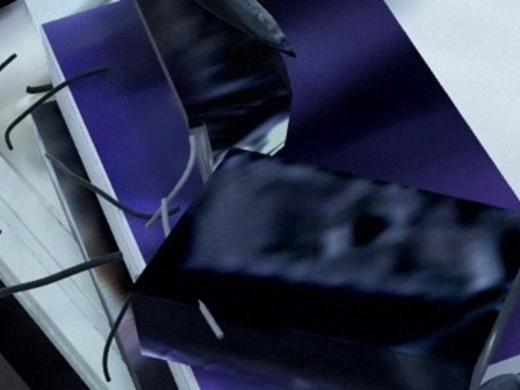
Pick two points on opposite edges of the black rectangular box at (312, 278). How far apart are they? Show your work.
Actual span ≈ 14.0 cm
Opposite edges: (162, 243), (507, 324)
Span in the image = √((507 − 162)² + (324 − 243)²) = 354 px
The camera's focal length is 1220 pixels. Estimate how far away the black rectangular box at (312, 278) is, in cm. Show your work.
Distance from the camera = focal length × actual span / span in the image = 1220 × 14.0 / 354 = 48.2 cm
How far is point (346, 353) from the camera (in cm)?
47.3
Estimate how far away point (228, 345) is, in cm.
49.3
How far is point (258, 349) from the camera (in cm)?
49.0
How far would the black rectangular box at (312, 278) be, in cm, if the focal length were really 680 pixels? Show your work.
Distance from the camera = focal length × actual span / span in the image = 680 × 14.0 / 354 = 26.9 cm
